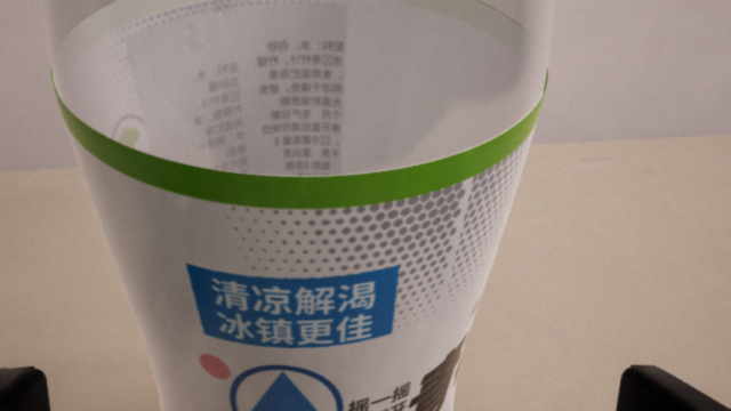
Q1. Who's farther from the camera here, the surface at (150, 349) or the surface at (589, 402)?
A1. surface at (589, 402)

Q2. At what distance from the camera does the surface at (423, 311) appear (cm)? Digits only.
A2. 9.7

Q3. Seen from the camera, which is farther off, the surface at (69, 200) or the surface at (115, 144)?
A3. surface at (69, 200)

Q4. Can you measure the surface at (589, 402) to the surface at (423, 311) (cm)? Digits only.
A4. 15.1

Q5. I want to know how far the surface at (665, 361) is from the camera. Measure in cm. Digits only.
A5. 24.0

